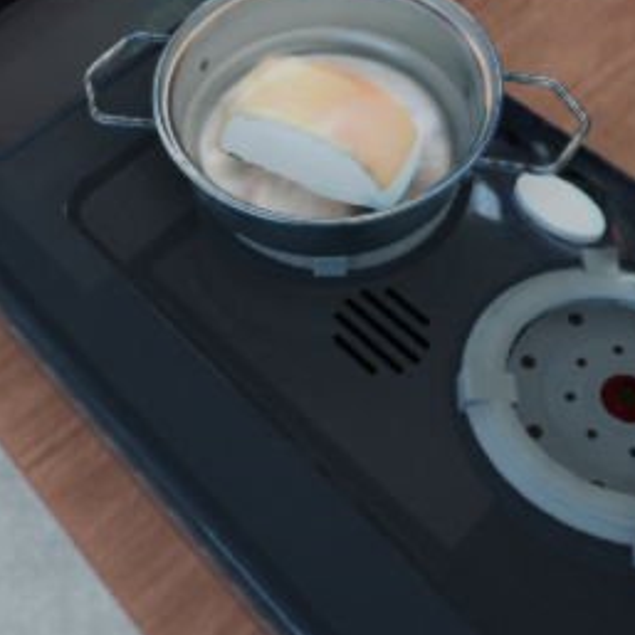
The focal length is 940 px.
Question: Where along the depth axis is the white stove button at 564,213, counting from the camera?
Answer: About 293 mm

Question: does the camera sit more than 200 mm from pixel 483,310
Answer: Yes

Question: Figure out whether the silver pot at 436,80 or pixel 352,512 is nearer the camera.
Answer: Pixel 352,512

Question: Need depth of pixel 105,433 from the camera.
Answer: About 270 mm

